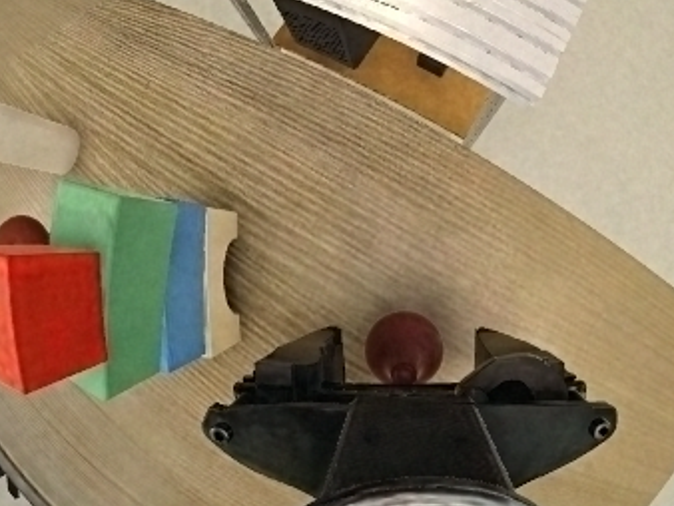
The estimated depth of the red cube at (52, 321) from the camera is 67 millimeters.
Checking the spot at pixel (174, 277) against the spot at pixel (316, 124), the one with less depth is the spot at pixel (174, 277).
From the lens, the blue rectangular block at (178, 351) is about 122 millimeters away.
Looking through the camera, the cream block at (218, 220) is about 151 millimeters away.
In this image, the depth of the pale cylinder at (44, 144) is roughly 161 millimeters.
From the viewpoint of this photo, the green rectangular block at (132, 291) is 95 millimeters away.
